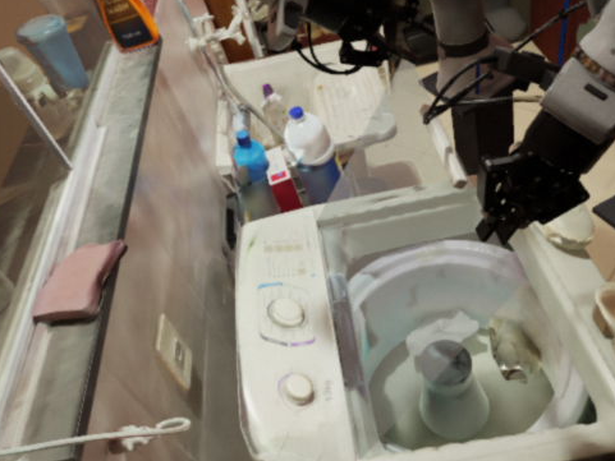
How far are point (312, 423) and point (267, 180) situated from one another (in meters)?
0.644

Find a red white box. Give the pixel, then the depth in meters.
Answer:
[279,166], 1.331 meters

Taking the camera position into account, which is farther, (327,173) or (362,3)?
(327,173)

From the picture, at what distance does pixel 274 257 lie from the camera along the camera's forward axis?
109.0 centimetres

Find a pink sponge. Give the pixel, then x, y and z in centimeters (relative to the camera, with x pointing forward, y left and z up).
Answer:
(79, 272), at (70.4, 27.7, -5.1)

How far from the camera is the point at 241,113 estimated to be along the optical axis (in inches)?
69.85

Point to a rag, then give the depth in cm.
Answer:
(506, 354), 122.4 cm

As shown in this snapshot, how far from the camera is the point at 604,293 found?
35.25 inches

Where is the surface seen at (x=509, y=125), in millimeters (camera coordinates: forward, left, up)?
(1505, -530, 275)

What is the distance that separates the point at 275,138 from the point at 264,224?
88.5 centimetres

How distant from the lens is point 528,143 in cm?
57.4

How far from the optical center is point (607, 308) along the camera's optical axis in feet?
2.880

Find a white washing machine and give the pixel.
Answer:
(324,446)

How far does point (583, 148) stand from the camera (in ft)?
1.778

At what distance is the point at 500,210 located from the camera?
2.040 ft

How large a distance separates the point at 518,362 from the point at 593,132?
0.836 meters

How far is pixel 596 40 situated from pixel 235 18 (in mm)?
1207

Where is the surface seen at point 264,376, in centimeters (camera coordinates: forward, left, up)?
(89.2, 6.7, -22.5)

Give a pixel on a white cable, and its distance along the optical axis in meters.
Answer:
(119,445), 0.665 meters

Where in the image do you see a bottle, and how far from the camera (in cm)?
(316, 180), 131.9 cm

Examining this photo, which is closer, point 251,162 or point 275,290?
point 275,290

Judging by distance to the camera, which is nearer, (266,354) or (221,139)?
(266,354)

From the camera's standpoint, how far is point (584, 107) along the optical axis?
481 millimetres
